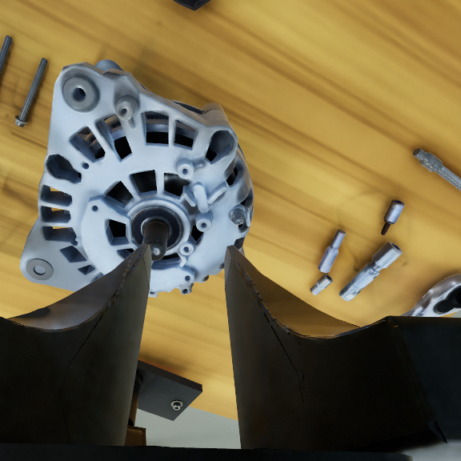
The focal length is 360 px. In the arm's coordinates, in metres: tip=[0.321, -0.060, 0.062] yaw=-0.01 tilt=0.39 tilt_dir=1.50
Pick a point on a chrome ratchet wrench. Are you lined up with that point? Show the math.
Chrome ratchet wrench: pixel (442, 298)
Going straight down, the gripper lands at: (188, 173)
Error right in the picture ≈ 0.275 m
Error up in the picture ≈ -0.175 m
Picture right, in the arm's axes = (cos(yaw), sin(yaw)) = (cos(-0.01), sin(-0.01)) = (1.000, -0.010)
Picture up, in the arm's axes = (-sin(yaw), cos(yaw)) = (0.010, 1.000)
Move = error right * picture right + error up * picture up = 0.275 * (1.000, -0.010) + (-0.175) * (0.010, 1.000) = (0.273, -0.178) m
Target = tip + move = (0.321, -0.060) + (0.273, -0.178) = (0.594, -0.238) m
Distance to move = sqrt(0.273^2 + (-0.178)^2) = 0.326 m
Lined up (within 0.02 m)? 0.326 >= 0.02, so no
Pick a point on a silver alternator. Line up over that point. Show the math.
Silver alternator: pixel (126, 194)
Going straight down, the gripper lands at: (188, 173)
Error right in the picture ≈ -0.041 m
Error up in the picture ≈ -0.024 m
Picture right, in the arm's axes = (cos(yaw), sin(yaw)) = (cos(-0.01), sin(-0.01)) = (1.000, -0.010)
Picture up, in the arm's axes = (-sin(yaw), cos(yaw)) = (0.010, 1.000)
Move = error right * picture right + error up * picture up = -0.041 * (1.000, -0.010) + (-0.024) * (0.010, 1.000) = (-0.041, -0.024) m
Target = tip + move = (0.321, -0.060) + (-0.041, -0.024) = (0.280, -0.084) m
Distance to move = sqrt((-0.041)^2 + (-0.024)^2) = 0.048 m
Lined up before the move (within 0.02 m)? 0.048 >= 0.02, so no
